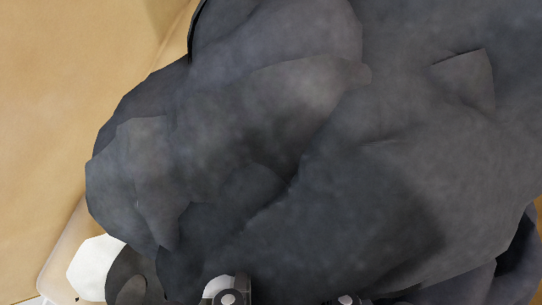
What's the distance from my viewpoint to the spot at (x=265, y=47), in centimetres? 9.8 cm.
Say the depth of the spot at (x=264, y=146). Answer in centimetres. 11.0 cm.
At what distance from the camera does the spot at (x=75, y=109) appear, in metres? 0.353 m.
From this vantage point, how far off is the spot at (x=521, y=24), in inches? 3.5 in.
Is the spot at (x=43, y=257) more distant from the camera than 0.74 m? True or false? False.
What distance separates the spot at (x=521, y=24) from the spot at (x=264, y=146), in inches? 3.5 in.
